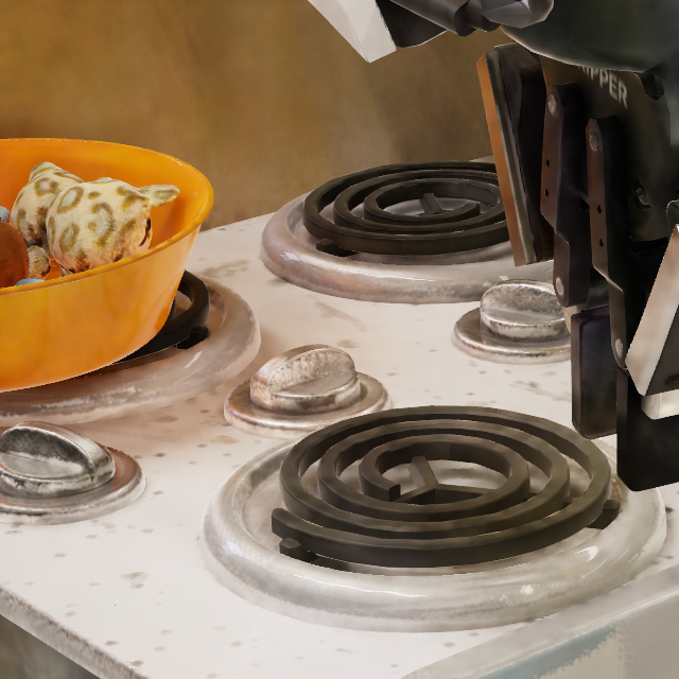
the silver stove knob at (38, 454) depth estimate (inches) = 31.8
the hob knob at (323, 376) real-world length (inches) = 1.4
